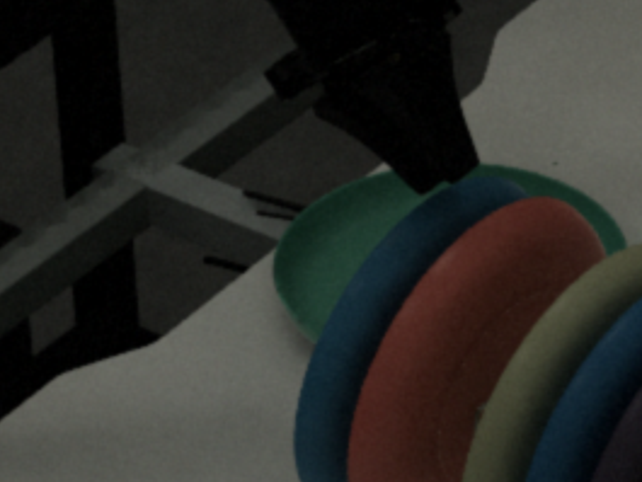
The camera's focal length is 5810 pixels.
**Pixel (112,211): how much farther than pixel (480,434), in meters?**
0.48

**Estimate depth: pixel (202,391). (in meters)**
3.18

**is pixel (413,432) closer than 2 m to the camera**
No

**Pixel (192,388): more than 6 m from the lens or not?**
No

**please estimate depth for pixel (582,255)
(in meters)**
3.00

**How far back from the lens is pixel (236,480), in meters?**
3.11

